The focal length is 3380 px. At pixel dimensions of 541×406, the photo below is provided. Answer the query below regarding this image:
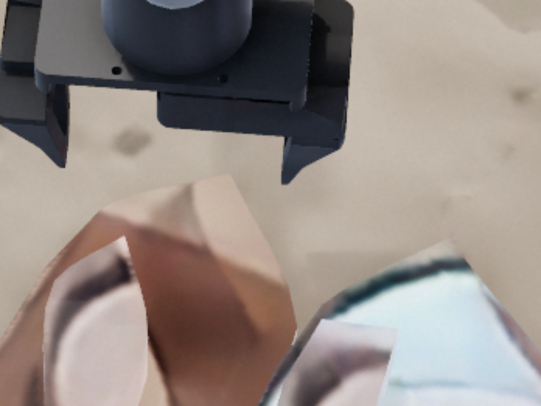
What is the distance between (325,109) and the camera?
1.273 m

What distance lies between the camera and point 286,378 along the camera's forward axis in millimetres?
1306

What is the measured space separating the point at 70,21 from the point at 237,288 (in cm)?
15.7

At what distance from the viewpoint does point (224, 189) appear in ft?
4.615

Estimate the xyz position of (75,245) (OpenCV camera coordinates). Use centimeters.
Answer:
(-8.0, 1.7, 138.3)

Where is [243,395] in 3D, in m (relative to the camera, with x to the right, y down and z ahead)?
(-0.011, 0.076, 1.336)

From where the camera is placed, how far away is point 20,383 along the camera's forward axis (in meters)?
1.335

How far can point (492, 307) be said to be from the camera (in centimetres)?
136.4

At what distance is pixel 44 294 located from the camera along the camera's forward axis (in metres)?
1.366

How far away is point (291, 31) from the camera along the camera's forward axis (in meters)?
1.272

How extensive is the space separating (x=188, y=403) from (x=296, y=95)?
0.146 metres

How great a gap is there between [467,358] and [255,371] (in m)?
0.084

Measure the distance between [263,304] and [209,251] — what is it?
3.5 cm

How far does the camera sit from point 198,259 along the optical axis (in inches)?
54.37

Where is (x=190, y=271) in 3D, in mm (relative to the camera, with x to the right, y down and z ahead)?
(-33, 28, 1377)

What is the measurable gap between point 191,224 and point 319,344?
10.2 centimetres

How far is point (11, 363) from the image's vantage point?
1342 mm

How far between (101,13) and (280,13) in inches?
2.68
